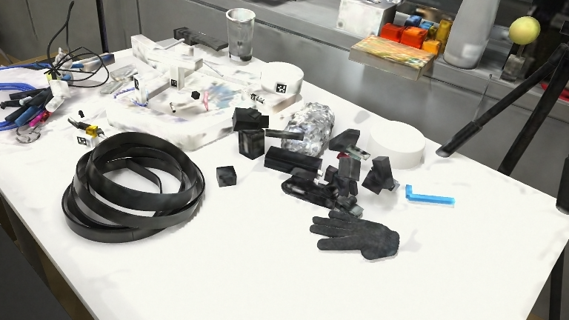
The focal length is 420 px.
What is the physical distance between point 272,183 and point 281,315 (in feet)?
0.974

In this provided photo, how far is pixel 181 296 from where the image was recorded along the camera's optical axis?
2.044ft

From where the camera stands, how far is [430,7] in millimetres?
1623

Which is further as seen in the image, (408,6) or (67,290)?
(408,6)

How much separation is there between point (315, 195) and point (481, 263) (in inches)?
12.35

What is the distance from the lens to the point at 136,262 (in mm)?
663

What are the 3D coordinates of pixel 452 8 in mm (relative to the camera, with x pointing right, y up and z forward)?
(631, 570, 1590)

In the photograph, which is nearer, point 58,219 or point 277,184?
point 58,219

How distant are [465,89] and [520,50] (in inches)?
6.88

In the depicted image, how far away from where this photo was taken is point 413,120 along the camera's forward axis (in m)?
1.424

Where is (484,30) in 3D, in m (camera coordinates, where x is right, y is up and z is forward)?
(0.570, 0.370, 1.202)

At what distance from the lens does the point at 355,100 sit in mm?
1505

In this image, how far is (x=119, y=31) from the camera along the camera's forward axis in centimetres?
200.5

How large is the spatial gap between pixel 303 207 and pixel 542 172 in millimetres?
887

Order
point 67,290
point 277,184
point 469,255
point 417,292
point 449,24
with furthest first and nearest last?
1. point 67,290
2. point 449,24
3. point 277,184
4. point 469,255
5. point 417,292

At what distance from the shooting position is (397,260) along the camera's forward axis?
72.5cm

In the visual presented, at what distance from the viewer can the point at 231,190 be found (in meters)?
0.820

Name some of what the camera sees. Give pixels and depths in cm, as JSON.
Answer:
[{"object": "black hoop", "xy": [112, 212], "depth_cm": 66.3}, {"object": "black hoops", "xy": [128, 235], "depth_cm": 68.3}]
